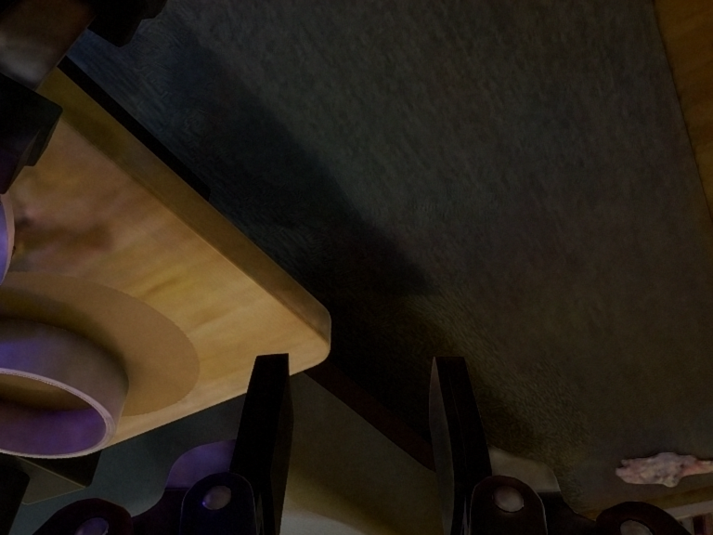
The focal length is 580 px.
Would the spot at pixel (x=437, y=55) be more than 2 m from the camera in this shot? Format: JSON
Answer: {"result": false}
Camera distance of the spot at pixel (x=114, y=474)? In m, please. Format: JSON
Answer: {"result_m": 1.228}
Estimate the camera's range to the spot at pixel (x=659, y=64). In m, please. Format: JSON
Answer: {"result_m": 1.015}
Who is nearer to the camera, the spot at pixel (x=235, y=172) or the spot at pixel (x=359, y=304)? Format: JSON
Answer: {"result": "spot at pixel (x=235, y=172)"}
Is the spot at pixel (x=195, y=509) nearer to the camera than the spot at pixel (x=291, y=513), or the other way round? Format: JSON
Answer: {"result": "spot at pixel (x=195, y=509)"}
